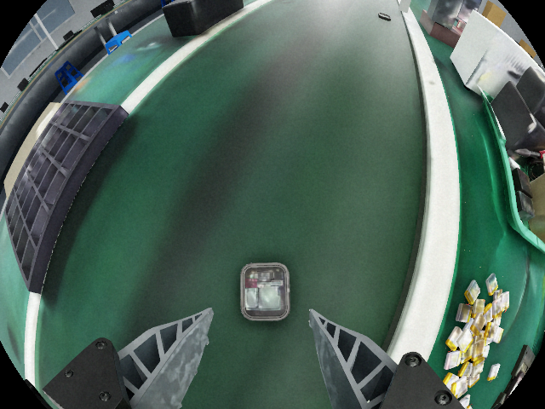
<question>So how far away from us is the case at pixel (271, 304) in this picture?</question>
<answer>0.139m</answer>
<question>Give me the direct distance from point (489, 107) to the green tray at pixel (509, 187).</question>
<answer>0.155m</answer>
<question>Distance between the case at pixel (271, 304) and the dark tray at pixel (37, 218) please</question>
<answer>0.339m</answer>
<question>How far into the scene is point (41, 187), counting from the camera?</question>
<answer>0.183m</answer>
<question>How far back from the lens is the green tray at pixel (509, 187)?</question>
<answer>0.131m</answer>
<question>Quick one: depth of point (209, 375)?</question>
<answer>0.125m</answer>
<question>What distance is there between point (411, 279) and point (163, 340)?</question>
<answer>0.171m</answer>
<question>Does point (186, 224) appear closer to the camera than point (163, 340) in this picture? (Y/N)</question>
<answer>N</answer>
